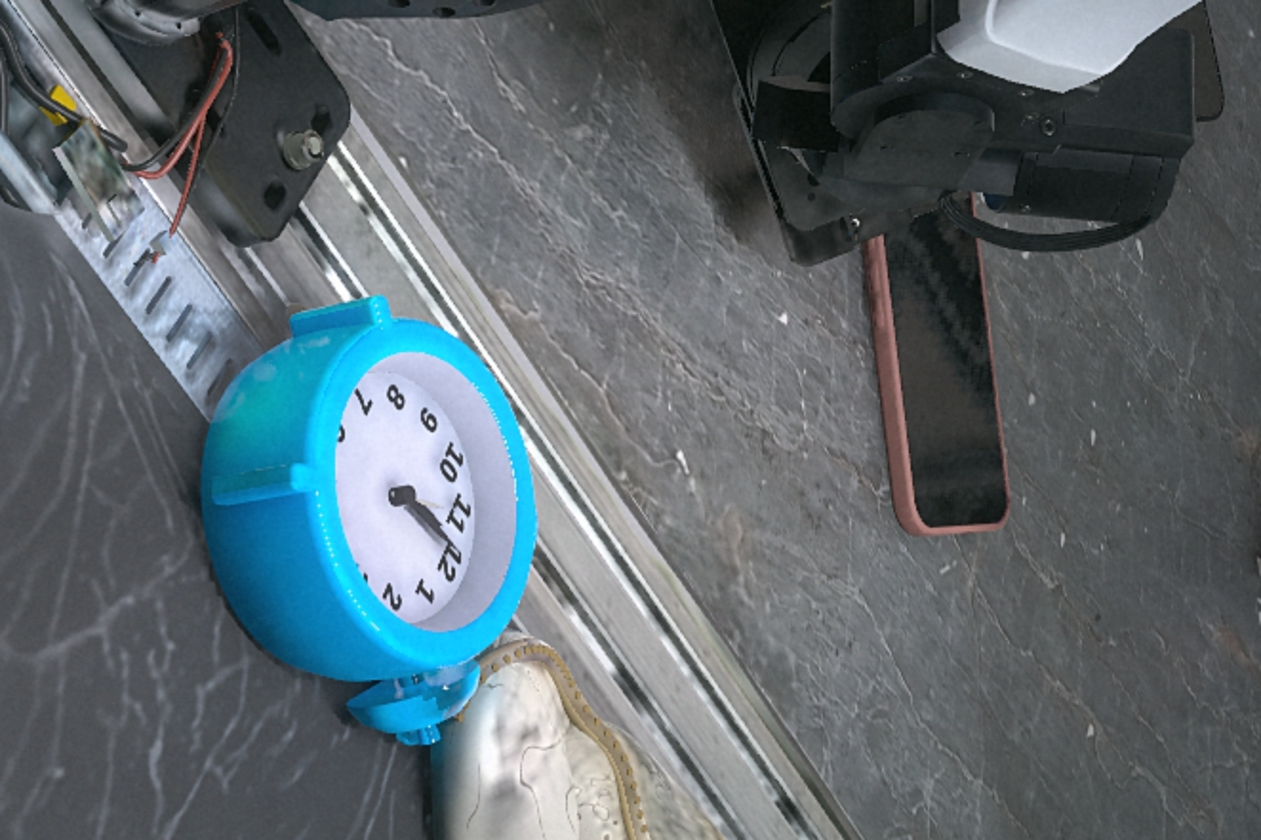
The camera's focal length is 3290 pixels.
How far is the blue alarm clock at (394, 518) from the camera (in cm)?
100.1
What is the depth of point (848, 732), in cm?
122.4
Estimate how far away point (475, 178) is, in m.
1.095
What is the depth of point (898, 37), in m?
0.958
